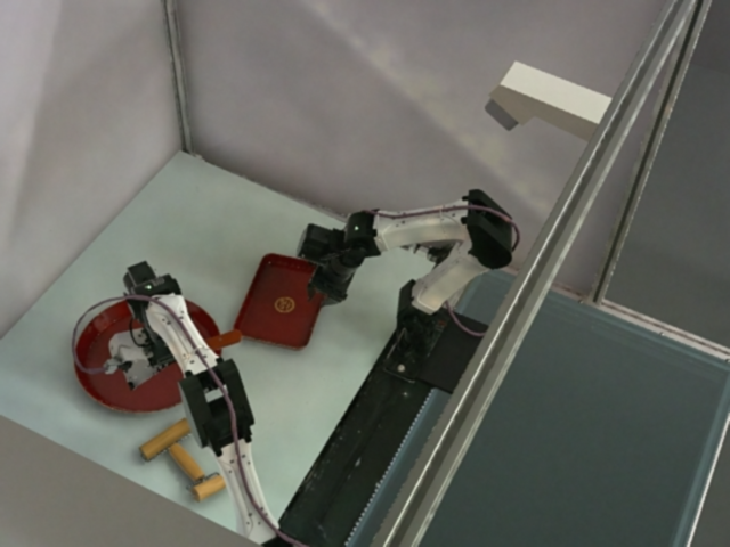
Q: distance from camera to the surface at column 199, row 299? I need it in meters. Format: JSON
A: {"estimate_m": 2.20}
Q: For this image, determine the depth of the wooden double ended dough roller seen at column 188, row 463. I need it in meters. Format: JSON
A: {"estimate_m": 1.90}
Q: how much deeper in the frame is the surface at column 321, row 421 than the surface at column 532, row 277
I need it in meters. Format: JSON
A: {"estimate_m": 1.03}
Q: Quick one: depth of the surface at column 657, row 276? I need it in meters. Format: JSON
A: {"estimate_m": 3.32}
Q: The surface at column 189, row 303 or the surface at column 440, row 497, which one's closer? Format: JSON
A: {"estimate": "surface at column 440, row 497"}
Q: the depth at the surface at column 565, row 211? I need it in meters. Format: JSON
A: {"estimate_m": 1.03}
